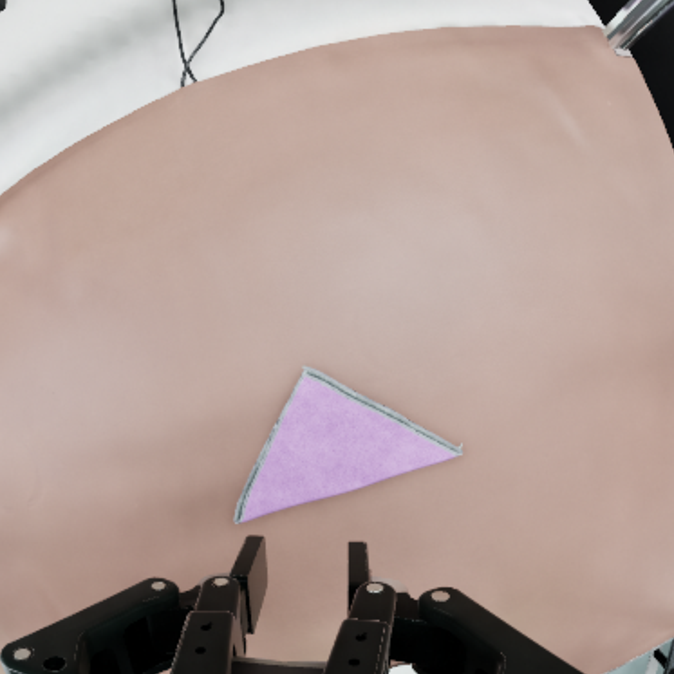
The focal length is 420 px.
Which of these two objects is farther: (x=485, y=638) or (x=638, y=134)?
(x=638, y=134)

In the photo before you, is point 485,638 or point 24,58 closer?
point 485,638

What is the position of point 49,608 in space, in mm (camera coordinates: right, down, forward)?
(-540, 474, 524)

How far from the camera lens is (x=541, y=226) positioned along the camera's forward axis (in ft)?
1.695

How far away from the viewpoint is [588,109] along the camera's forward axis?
51.1 cm

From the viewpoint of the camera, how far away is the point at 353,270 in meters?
0.518

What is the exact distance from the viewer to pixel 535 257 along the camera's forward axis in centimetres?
51.7

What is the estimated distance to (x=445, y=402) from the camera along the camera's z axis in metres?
0.521

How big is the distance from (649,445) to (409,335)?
1.427 ft

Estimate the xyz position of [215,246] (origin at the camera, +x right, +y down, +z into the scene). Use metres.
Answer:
(-0.153, -0.119, 0.517)

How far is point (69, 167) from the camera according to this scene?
0.515m

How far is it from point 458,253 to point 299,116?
0.913ft

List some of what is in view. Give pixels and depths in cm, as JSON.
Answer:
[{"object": "purple towel", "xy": [355, 447], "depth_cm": 51.1}]

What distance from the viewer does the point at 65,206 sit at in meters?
0.514

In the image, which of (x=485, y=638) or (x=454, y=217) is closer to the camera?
(x=485, y=638)

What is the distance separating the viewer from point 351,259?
518 mm

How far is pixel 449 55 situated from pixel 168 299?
20.80 inches

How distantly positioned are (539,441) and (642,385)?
7.93 inches
